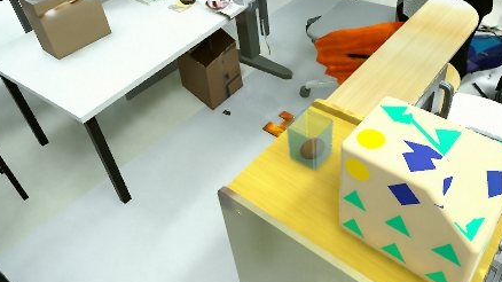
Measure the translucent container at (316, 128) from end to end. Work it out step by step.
True size ≈ 9.9 cm
Edges: (308, 168), (310, 110)
Size in the image = √((310 - 308)² + (168 - 110)²) = 58 px
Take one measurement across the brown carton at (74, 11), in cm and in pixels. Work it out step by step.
True size ≈ 32.2 cm
Edges: (33, 30), (99, 0)
Size in the image = √((99 - 33)² + (30 - 0)²) = 72 px
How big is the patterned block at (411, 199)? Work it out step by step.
True size ≈ 19.9 cm
Edges: (386, 255), (449, 121)
Size in the image = √((449 - 386)² + (255 - 121)²) = 148 px
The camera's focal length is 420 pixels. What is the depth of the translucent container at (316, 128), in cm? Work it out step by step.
Distance from the camera = focal length · true size / size in the image = 420 · 9.9 / 58 = 71.7 cm
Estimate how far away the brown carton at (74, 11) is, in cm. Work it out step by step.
Distance from the camera = focal length · true size / size in the image = 420 · 32.2 / 72 = 187.8 cm
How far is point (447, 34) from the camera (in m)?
1.042
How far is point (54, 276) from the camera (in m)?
1.717
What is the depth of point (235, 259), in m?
0.819
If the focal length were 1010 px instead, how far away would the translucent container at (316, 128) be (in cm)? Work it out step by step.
Distance from the camera = focal length · true size / size in the image = 1010 · 9.9 / 58 = 172.4 cm
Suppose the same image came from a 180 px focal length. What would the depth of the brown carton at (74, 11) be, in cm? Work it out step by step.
Distance from the camera = focal length · true size / size in the image = 180 · 32.2 / 72 = 80.5 cm
